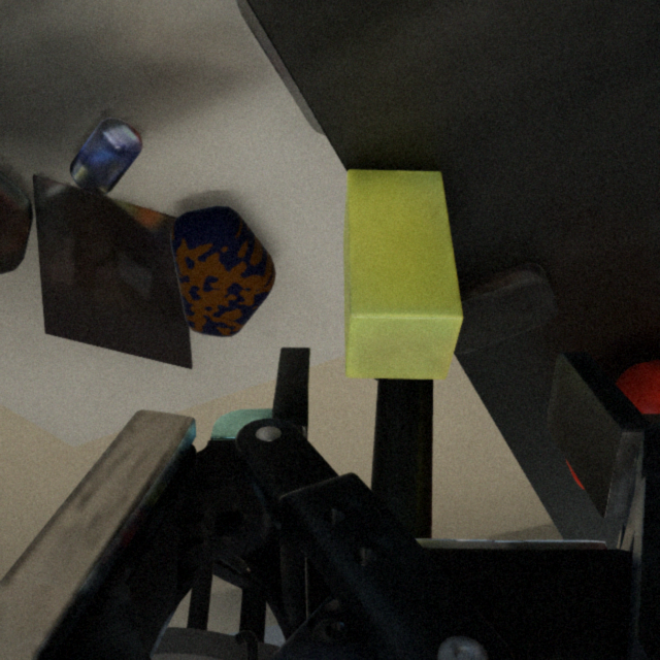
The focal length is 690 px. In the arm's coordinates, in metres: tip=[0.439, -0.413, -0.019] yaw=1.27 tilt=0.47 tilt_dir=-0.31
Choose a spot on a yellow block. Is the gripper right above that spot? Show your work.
Yellow block: at (410, 303)
Spot straight below the gripper: (424, 326)
Gap right in the image ≈ -0.003 m
Gap up in the image ≈ 0.004 m
Image right, in the arm's axes = (cos(yaw), sin(yaw)) = (cos(1.27), sin(1.27)) = (0.296, 0.955)
Image up, in the arm's axes = (-sin(yaw), cos(yaw)) = (-0.955, 0.296)
Move = gap right × image right + gap up × image up = -0.003 × (0.296, 0.955) + 0.004 × (-0.955, 0.296) = (-0.005, -0.002) m
Goal = tip + move = (0.439, -0.413) + (-0.005, -0.002) = (0.434, -0.415) m
Length of the move = √((-0.005)² + (-0.002)²) = 0.005 m
Lined up (within 0.02 m)? 0.005 < 0.02, so yes
